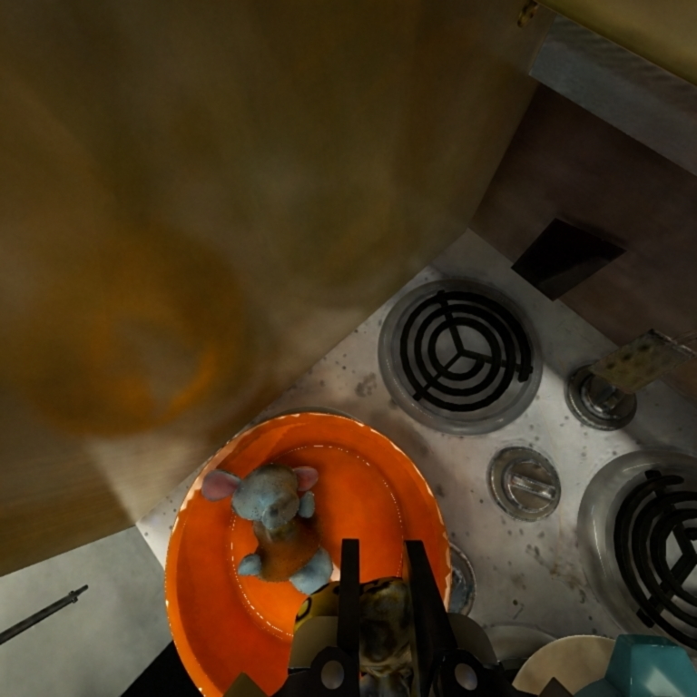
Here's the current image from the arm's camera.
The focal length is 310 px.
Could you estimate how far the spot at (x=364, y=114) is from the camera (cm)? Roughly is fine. Its depth is about 10 centimeters.
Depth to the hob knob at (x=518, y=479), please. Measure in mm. About 221 millimeters from the camera.
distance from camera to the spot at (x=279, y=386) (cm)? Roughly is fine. Roughly 24 centimeters.
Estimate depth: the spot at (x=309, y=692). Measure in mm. It's 67 millimeters away.
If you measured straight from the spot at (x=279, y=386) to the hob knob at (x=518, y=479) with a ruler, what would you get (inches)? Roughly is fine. About 7 inches apart.
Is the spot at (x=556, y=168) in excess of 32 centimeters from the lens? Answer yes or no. no
